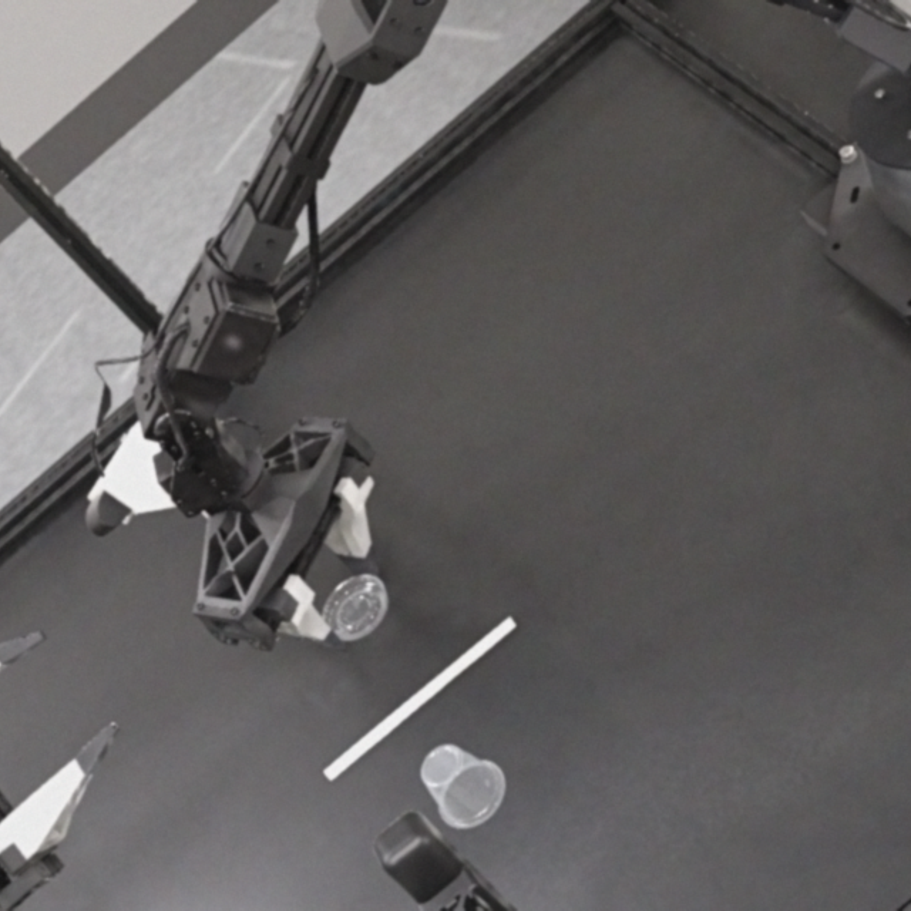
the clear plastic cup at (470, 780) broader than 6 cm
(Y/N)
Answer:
N
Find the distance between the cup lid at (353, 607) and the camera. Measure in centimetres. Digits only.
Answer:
134
